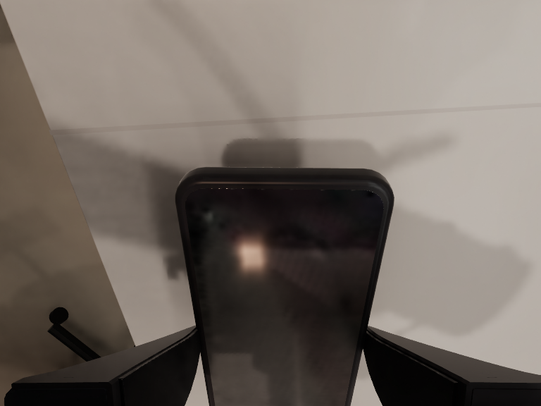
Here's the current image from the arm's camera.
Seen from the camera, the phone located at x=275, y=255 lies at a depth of 14 cm.
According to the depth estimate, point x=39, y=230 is 115 cm from the camera.
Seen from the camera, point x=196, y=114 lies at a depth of 17 cm.
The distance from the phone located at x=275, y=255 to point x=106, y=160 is 11 cm.
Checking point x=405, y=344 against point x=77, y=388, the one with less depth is point x=77, y=388.
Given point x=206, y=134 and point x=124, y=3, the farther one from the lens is point x=206, y=134.
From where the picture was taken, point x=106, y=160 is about 19 cm away.
